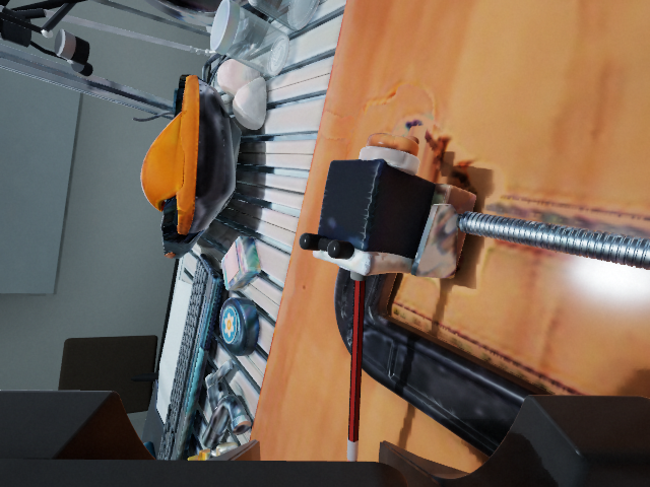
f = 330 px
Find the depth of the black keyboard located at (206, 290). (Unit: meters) 0.516 m
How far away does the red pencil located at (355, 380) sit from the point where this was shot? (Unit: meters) 0.200 m
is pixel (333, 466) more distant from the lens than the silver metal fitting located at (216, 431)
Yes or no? No
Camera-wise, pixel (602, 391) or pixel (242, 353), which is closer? Pixel (602, 391)
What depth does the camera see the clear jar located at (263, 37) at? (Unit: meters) 0.413 m
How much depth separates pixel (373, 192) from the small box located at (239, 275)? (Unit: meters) 0.266 m
